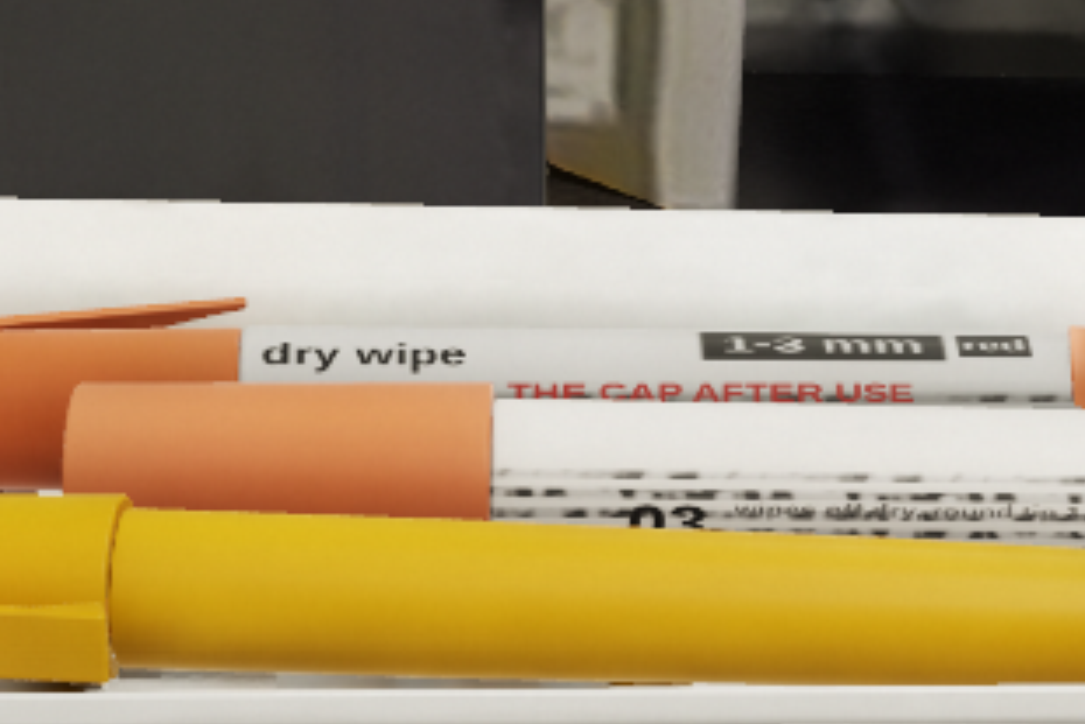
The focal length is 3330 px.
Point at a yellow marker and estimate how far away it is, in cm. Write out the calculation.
Location: (621, 585)
Edge pixels: (669, 681), (674, 528)
Size in pixels = √((674 − 669)² + (681 − 528)²) = 153 px
Actual size ≈ 1.5 cm
Depth = focal length × actual size ÷ size in pixels = 3330 × 1.5 ÷ 153 = 32.6 cm
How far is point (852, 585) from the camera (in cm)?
31.5
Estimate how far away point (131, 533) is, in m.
0.310
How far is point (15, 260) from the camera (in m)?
0.361
